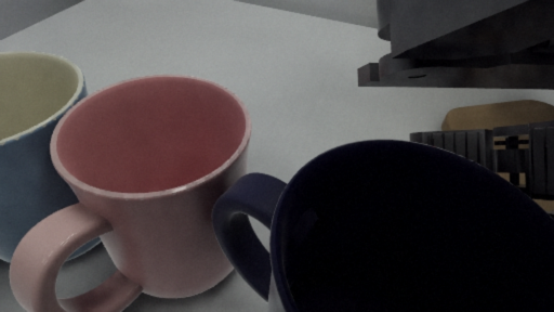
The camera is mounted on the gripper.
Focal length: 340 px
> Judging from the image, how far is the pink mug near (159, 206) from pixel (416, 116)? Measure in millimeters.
It's about 270 mm.
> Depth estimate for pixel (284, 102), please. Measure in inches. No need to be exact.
Around 13 in.
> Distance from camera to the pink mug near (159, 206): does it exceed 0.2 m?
No.
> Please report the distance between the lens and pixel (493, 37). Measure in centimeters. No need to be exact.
Estimated at 4 cm.
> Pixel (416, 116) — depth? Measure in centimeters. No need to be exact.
Maybe 32 cm.
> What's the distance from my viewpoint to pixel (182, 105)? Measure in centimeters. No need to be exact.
Somewhere near 18 cm.
